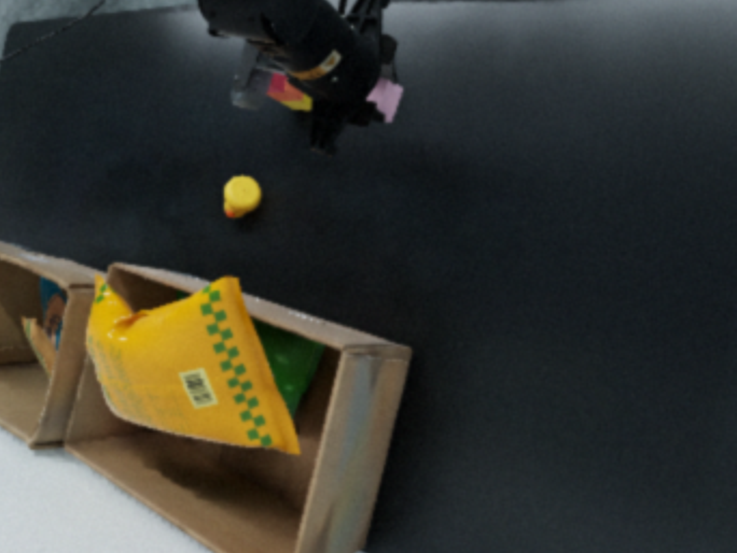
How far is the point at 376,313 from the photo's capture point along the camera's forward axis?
630mm

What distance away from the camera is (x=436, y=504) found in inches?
23.10

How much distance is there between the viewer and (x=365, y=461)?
55.4 centimetres

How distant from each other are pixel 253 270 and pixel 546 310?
331 millimetres

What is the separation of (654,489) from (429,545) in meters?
0.197

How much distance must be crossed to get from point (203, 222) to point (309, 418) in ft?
0.951

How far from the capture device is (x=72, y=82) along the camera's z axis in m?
0.912

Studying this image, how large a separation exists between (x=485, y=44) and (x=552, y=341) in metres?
0.296

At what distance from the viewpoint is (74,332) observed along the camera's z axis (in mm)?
595

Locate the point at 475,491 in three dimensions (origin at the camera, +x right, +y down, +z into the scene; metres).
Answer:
(0.089, 0.192, 0.573)

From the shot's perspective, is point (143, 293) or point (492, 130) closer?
point (492, 130)

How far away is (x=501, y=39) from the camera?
597 mm

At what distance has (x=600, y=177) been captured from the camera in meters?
0.550

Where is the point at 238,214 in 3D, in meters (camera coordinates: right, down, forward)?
(-0.164, -0.078, 0.702)

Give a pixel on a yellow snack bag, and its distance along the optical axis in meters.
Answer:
(145, 356), 0.479 meters

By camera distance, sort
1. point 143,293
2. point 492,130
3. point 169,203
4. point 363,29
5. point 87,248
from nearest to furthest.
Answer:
point 363,29, point 492,130, point 143,293, point 169,203, point 87,248

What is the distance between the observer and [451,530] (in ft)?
1.900

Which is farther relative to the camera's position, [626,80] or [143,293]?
[143,293]
